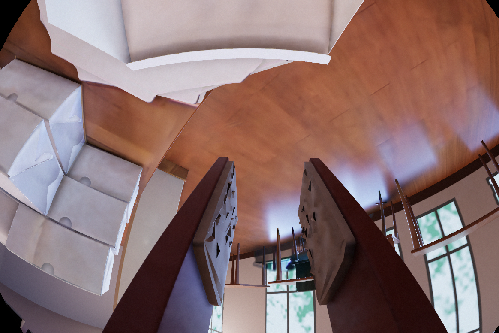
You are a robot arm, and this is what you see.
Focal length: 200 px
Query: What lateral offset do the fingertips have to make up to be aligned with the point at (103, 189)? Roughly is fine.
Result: 23 centimetres to the left
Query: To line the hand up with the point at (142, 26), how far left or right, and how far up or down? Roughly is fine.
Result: 9 centimetres to the left, then 9 centimetres up
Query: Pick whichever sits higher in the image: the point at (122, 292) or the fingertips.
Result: The fingertips
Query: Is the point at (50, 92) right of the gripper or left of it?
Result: Left
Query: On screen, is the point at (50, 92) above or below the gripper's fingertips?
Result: Above
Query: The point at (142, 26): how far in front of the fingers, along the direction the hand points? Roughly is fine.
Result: 8 centimetres
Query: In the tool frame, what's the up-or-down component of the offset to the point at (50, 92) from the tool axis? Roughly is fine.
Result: 7 centimetres up
